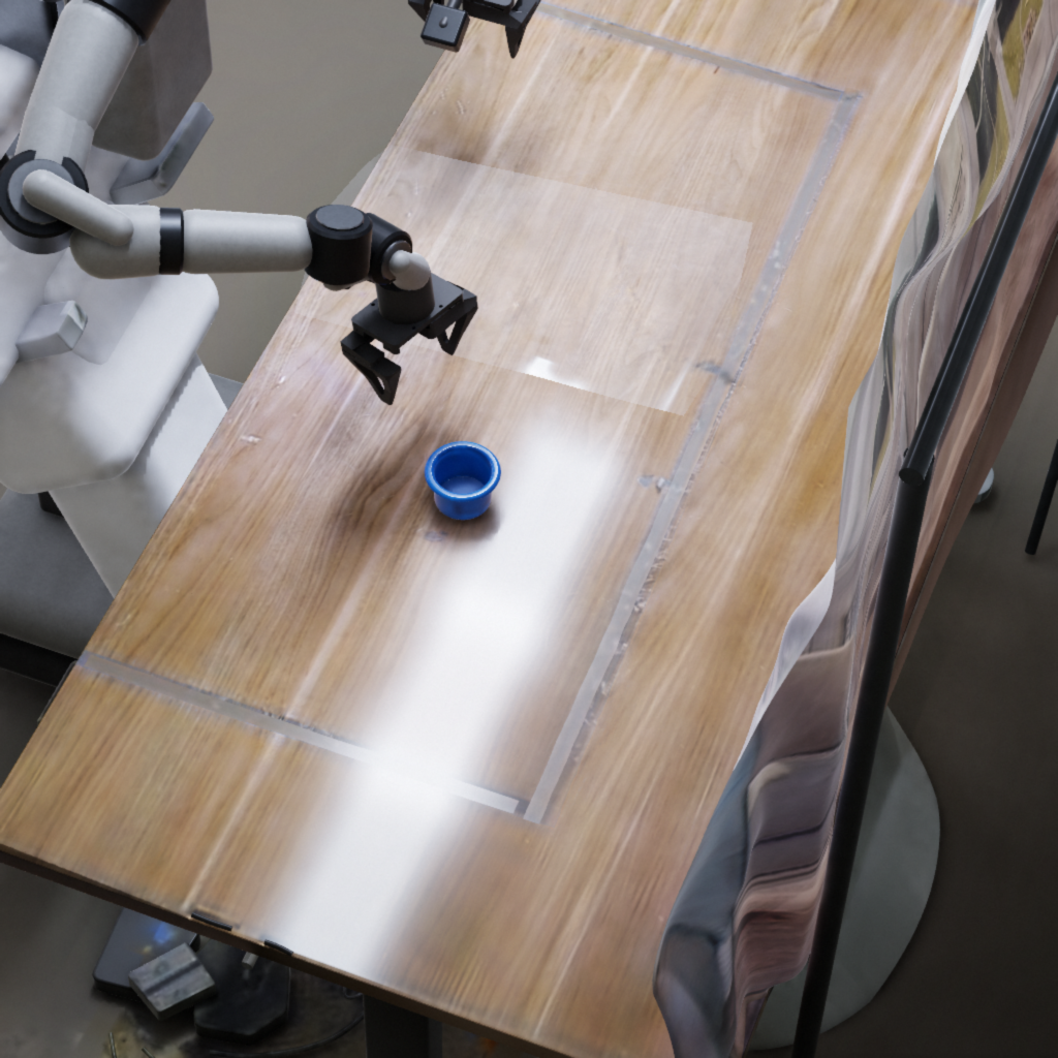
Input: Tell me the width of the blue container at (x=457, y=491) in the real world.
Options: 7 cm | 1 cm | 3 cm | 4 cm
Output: 7 cm
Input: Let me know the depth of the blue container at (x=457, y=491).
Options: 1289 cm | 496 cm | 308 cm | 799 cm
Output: 308 cm
